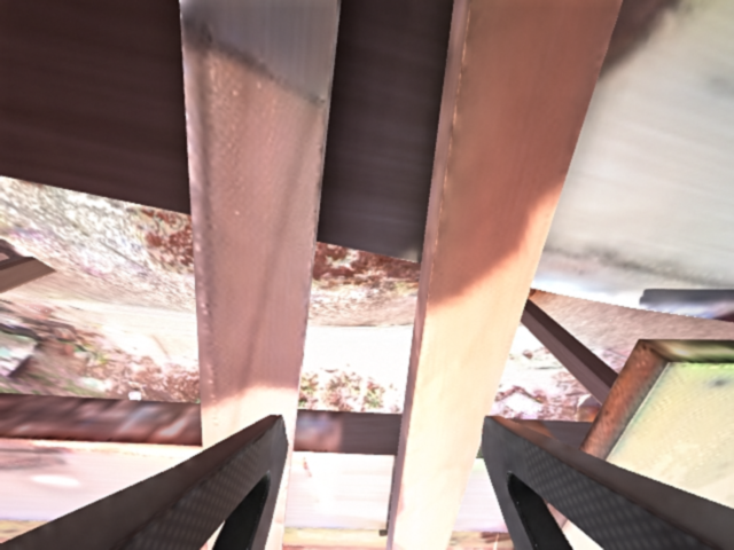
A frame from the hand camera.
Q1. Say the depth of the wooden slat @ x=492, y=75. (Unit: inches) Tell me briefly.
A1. Approximately 3 inches.

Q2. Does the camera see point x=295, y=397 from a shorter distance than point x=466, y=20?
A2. no

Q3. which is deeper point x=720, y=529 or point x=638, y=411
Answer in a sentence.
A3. The more distant is point x=638, y=411.

